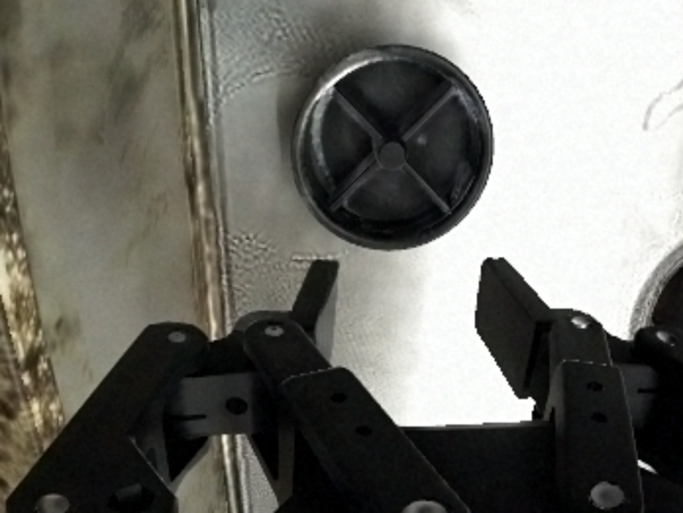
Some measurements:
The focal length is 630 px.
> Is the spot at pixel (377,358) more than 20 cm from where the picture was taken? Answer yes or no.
Yes
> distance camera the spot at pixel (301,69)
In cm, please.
26.0
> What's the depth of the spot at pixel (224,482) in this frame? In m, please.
0.367
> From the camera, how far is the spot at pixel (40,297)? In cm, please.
16.9
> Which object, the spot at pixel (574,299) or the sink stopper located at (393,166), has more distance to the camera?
spot at pixel (574,299)
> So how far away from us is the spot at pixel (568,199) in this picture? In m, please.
0.278
